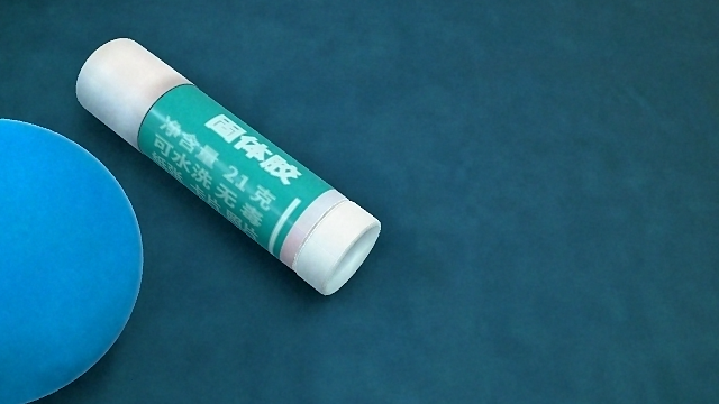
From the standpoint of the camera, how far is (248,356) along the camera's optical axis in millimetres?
187

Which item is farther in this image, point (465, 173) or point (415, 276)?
point (465, 173)

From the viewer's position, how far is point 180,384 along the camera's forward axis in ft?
0.595

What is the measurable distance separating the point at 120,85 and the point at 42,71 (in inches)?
1.88

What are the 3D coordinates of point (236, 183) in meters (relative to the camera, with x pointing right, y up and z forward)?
(-0.032, 0.005, 0.187)

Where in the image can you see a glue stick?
(256,190)

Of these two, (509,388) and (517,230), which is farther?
(517,230)

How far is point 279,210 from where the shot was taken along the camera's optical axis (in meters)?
0.184

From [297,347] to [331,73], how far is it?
97mm

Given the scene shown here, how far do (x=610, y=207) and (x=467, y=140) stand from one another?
49mm

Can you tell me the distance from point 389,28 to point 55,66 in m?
0.113

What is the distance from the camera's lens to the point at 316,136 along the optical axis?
0.226 metres

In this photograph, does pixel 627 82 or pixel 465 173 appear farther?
pixel 627 82

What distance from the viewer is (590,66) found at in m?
0.255

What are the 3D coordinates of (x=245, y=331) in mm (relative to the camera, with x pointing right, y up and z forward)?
(-30, -35, 190)

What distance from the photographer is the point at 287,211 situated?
0.183 metres

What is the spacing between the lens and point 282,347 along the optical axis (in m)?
0.189

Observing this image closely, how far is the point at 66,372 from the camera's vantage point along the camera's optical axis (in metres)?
0.149
